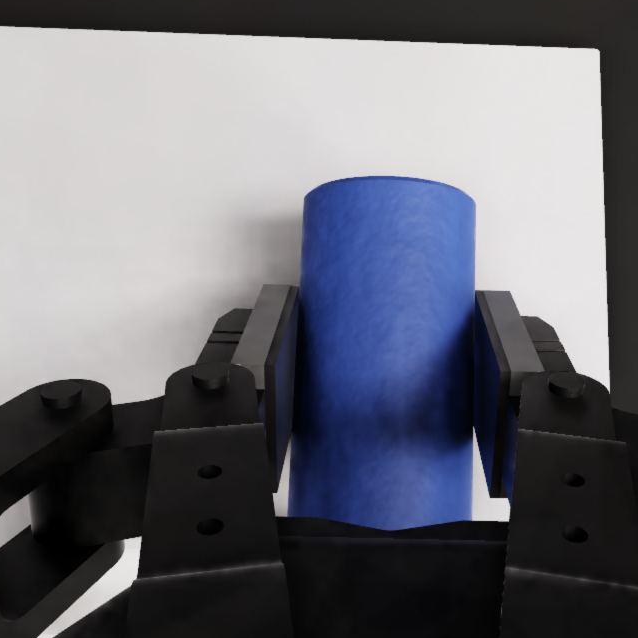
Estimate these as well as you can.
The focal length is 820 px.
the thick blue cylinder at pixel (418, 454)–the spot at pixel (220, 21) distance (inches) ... 4.8
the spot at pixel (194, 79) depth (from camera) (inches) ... 7.5
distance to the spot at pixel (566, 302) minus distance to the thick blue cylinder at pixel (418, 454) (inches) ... 1.7
